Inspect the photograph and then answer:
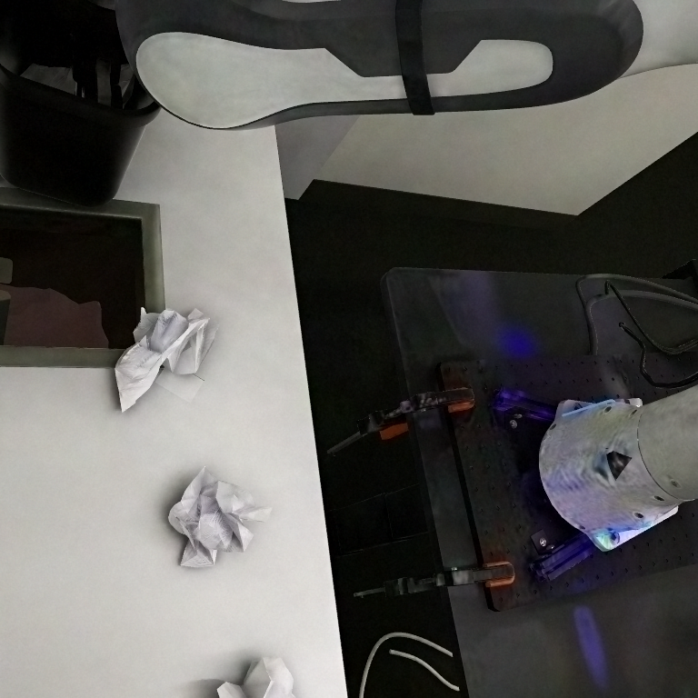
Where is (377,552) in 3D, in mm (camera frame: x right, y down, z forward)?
(64, 454, 1590)

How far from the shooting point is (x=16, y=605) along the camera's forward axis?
520 millimetres

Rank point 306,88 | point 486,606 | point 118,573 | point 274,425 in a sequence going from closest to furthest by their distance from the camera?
point 306,88 → point 118,573 → point 274,425 → point 486,606

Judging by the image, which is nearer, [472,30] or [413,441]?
[472,30]

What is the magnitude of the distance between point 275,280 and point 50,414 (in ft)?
0.814

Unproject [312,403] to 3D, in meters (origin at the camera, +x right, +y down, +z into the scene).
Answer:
(-0.085, 0.127, 1.643)

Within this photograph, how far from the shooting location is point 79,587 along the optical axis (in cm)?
54.2

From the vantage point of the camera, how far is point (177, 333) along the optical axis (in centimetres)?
59.8

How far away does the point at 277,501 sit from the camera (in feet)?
2.081

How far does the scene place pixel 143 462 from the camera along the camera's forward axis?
1.950 feet

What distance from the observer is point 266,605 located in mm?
599

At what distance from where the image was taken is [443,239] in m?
1.998

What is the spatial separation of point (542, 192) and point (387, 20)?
1.754 meters

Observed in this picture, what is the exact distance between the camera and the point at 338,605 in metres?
1.509

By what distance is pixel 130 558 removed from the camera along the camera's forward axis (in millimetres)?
565

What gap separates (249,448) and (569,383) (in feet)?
1.723

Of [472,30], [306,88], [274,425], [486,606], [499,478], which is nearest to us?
[472,30]

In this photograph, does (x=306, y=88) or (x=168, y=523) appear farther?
(x=168, y=523)

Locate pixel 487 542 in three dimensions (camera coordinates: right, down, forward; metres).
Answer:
(0.164, 0.228, 0.840)

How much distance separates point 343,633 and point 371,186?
3.478 feet

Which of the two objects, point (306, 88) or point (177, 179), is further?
point (177, 179)

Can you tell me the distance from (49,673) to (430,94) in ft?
1.550

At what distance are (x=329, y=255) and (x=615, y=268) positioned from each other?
3.365 ft
